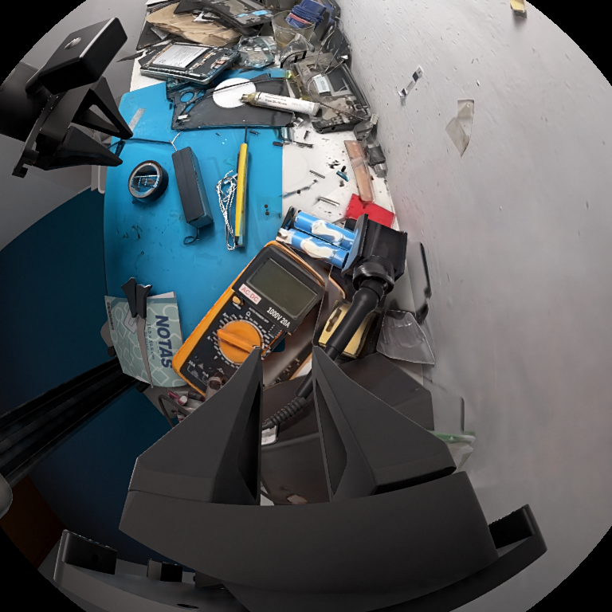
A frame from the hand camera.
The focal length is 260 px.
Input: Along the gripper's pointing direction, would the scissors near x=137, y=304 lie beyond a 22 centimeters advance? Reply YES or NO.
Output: NO
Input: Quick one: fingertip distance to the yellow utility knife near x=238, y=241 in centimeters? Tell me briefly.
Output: The yellow utility knife near x=238, y=241 is 18.6 centimeters away.
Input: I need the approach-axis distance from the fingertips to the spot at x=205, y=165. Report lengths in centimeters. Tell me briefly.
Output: Roughly 24.2 centimeters ahead of the tips.
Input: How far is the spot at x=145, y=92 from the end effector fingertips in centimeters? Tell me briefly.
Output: The spot at x=145, y=92 is 43.9 centimeters away.
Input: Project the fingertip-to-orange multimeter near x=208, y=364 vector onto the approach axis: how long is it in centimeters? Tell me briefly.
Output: 11.0 centimeters more.
